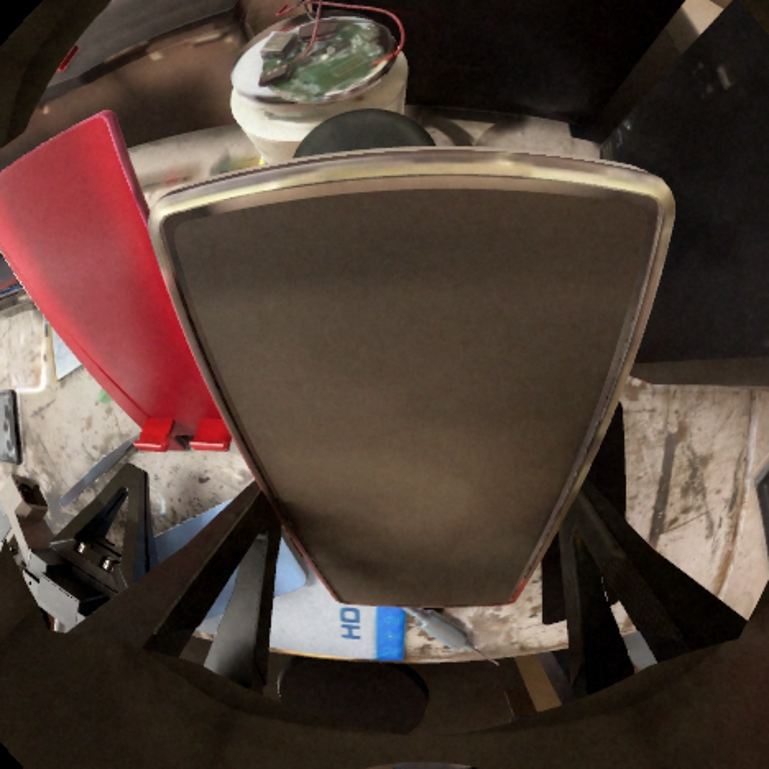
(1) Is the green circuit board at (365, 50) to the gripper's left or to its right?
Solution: Left.
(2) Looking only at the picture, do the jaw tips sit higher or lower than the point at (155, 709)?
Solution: Higher.
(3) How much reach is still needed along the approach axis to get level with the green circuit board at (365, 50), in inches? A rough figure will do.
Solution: 5 in.
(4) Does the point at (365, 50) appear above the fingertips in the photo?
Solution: Yes.
